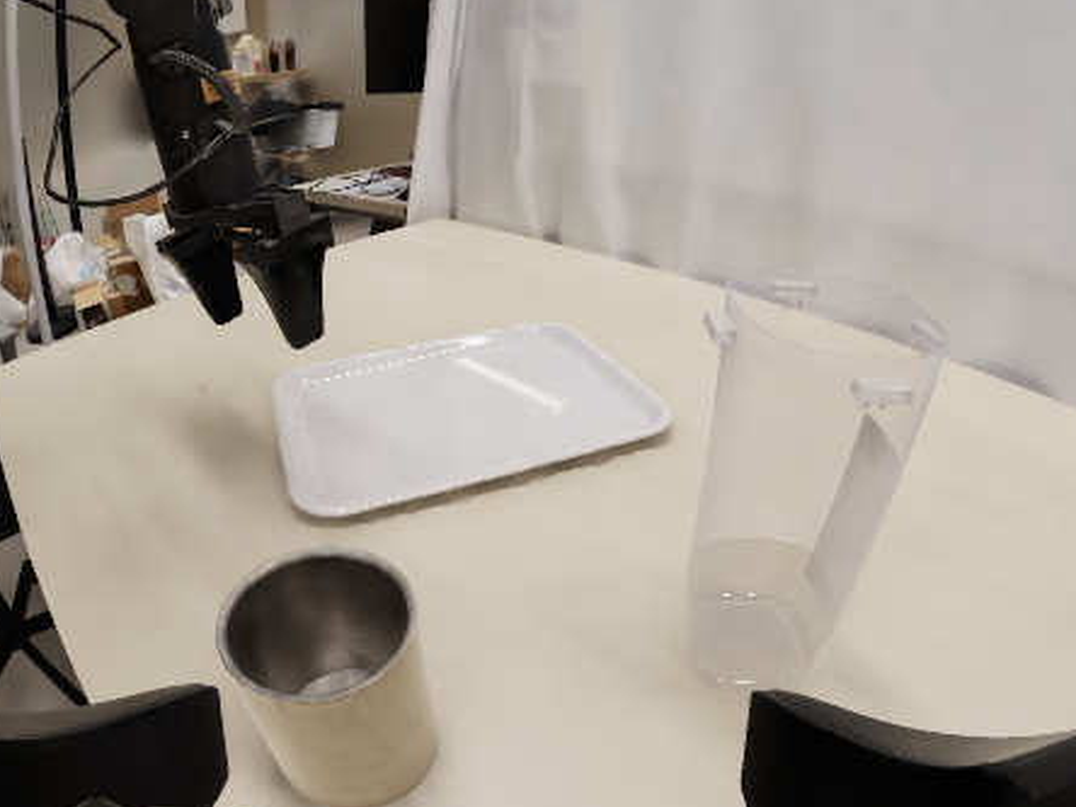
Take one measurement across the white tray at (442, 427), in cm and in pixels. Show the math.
Real size: about 26.2 cm
Edge pixels: (281, 449), (636, 378)
Size in the image = sqrt((636 - 281)^2 + (449 - 378)^2) = 362 px
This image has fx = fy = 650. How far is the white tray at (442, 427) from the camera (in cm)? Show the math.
Depth = focal length * real size / size in the image = 650 * 26.2 / 362 = 47.0 cm
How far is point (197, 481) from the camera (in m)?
0.39
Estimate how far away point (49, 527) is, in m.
0.34
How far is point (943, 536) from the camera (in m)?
0.34
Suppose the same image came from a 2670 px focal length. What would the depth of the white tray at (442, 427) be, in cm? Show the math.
Depth = focal length * real size / size in the image = 2670 * 26.2 / 362 = 193.2 cm
